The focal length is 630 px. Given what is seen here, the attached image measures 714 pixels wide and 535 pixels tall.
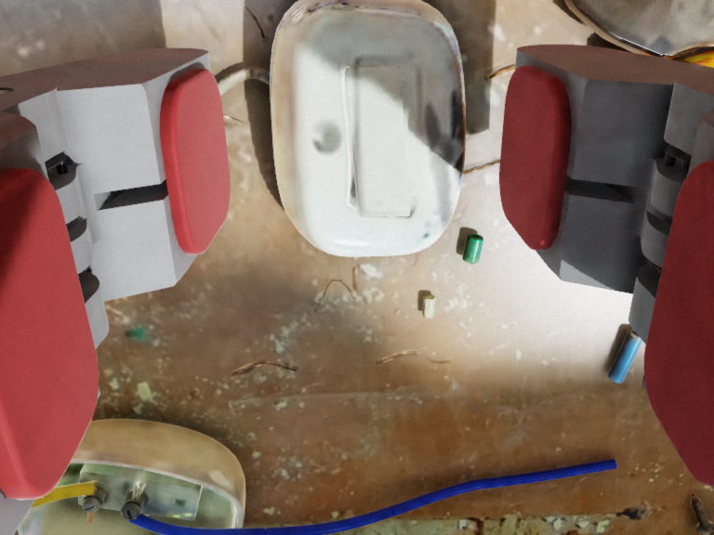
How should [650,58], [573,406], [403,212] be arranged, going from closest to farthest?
[650,58] < [403,212] < [573,406]

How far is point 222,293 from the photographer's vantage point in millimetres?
180

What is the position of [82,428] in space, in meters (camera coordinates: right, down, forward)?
(-0.031, 0.018, 0.072)

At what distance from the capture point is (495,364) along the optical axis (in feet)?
0.640

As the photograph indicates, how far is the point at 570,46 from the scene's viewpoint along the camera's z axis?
12.9 cm

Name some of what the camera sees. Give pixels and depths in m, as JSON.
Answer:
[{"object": "blue wire", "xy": [495, 482], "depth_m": 0.210}, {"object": "short blue cylinder", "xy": [630, 345], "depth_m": 0.189}, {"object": "white small switch", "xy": [396, 152], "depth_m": 0.137}]

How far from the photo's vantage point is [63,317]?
0.223ft

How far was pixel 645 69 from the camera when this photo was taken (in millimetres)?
102

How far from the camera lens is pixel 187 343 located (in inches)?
7.31

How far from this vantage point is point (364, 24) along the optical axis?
130mm

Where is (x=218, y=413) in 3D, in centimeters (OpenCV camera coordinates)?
(-4.3, 4.5, 19.7)

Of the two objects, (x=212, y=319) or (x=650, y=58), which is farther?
(x=212, y=319)

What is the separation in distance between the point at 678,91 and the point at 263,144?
0.345 ft

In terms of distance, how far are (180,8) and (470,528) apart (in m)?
0.189

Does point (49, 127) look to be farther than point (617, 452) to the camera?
No

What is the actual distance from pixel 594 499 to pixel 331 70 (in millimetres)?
176

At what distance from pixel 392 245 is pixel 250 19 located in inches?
2.50

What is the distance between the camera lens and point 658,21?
0.140m
